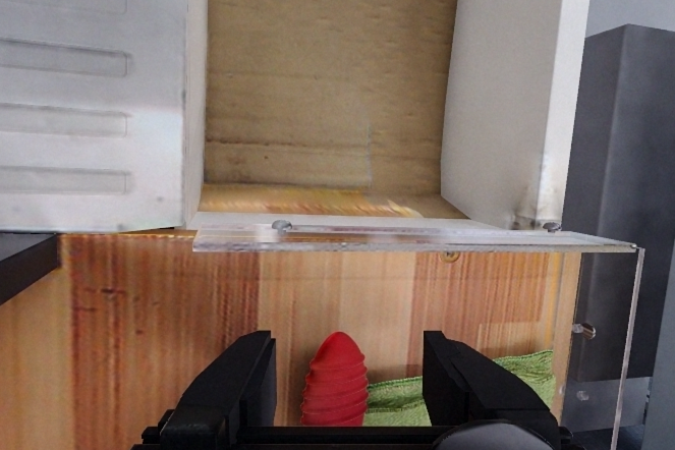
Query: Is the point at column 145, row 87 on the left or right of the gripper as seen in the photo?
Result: left
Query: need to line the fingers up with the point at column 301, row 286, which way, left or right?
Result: left
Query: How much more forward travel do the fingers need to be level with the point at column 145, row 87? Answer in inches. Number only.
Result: 0.2
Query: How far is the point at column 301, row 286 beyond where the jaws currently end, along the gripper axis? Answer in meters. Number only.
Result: 0.018
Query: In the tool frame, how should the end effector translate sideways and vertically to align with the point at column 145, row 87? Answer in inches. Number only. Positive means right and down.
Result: [-2.6, -3.5]
